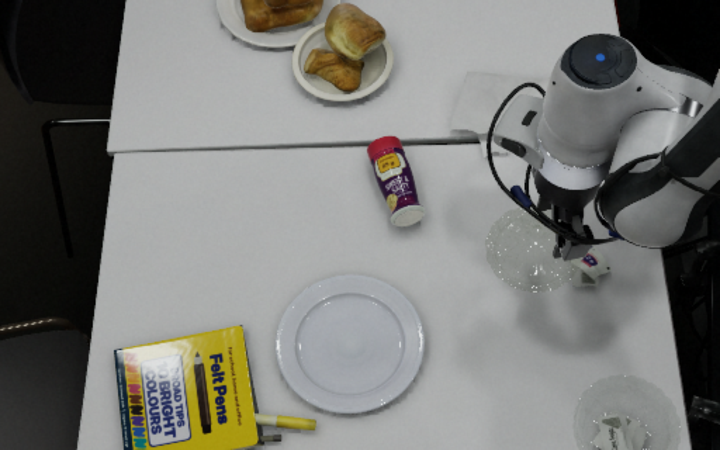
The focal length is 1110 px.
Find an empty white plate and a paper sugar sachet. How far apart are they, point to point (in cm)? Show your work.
Empty white plate: at (339, 322), depth ≈ 143.2 cm
Paper sugar sachet: at (612, 423), depth ≈ 133.8 cm
Gap in the image plane ≈ 35.1 cm
Depth gap = 143.2 - 133.8 = 9.4 cm
Total distance = √(gap in the image plane² + depth gap²) = √(35.1² + 9.4²) = 36.3 cm
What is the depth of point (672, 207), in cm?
101.9
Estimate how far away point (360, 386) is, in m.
1.389
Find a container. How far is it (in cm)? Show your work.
Pixel: (395, 186)
Edges: (384, 149), (410, 224)
Span in pixels = √((410 - 384)² + (224 - 149)²) = 79 px
True span ≈ 10.9 cm
Distance from the camera = focal length · true span / span in pixels = 1110 · 10.9 / 79 = 153.2 cm
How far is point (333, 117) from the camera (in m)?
1.591
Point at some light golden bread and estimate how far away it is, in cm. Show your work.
Pixel: (356, 26)
Edges: (330, 11), (371, 52)
Span in pixels = √((371 - 330)² + (52 - 11)²) = 58 px
True span ≈ 8.6 cm
Distance from the camera = focal length · true span / span in pixels = 1110 · 8.6 / 58 = 164.6 cm
